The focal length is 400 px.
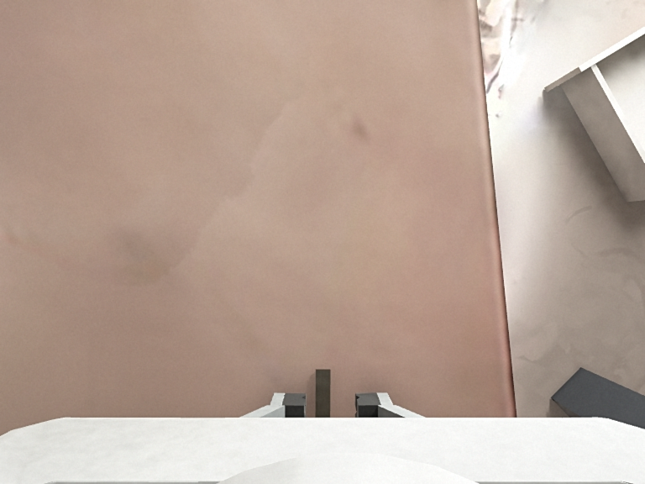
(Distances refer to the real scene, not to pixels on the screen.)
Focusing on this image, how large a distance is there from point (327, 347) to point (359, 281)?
0.034m

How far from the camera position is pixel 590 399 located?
1.165 meters

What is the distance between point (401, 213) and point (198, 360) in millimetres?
119

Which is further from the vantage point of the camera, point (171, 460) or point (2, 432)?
point (2, 432)

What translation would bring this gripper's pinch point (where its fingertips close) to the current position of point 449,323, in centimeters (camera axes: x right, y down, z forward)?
(5.7, -3.8, 0.7)

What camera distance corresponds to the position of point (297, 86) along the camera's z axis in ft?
0.627

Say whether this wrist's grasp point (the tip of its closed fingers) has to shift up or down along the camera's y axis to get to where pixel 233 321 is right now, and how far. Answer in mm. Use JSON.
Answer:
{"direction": "up", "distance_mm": 39}

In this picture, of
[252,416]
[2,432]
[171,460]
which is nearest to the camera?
[171,460]

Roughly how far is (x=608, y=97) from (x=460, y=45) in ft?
4.174

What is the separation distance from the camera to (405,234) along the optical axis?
0.626 ft

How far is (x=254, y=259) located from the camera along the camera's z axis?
0.621 ft

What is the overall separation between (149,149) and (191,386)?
0.374 feet

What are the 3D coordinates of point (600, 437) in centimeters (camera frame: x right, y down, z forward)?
(8.2, 5.8, 11.8)

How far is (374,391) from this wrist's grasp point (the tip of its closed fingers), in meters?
0.023

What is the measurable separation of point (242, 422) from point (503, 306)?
132 millimetres

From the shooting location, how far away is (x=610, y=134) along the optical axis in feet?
4.004

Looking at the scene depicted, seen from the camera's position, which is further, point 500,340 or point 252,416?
point 500,340

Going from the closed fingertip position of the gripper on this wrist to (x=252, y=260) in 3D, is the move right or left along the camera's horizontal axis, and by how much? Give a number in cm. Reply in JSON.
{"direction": "left", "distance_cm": 3.7}

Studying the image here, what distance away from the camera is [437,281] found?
191 millimetres

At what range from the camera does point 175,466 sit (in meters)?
0.103

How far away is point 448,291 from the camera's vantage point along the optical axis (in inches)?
7.50

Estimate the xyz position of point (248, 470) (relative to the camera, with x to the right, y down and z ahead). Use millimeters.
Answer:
(-11, 34, 59)

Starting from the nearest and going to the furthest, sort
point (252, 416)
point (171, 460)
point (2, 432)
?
1. point (171, 460)
2. point (252, 416)
3. point (2, 432)

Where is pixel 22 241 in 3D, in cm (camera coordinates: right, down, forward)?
(-14.1, 0.0, 18.8)

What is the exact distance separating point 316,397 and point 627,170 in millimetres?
1445

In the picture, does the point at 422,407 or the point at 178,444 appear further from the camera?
the point at 422,407

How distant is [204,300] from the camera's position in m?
0.188
